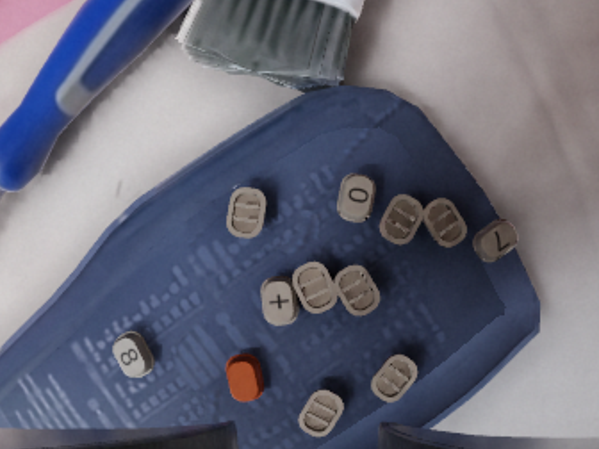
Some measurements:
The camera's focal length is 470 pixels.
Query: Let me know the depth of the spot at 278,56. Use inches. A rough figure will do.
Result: About 4 in
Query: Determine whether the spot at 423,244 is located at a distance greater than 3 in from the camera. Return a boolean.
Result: True
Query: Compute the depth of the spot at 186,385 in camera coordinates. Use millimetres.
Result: About 107 mm
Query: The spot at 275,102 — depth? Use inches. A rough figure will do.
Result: About 5 in
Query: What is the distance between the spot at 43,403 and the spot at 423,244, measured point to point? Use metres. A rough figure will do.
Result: About 0.11 m
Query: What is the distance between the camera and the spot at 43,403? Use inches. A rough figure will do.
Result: About 4 in
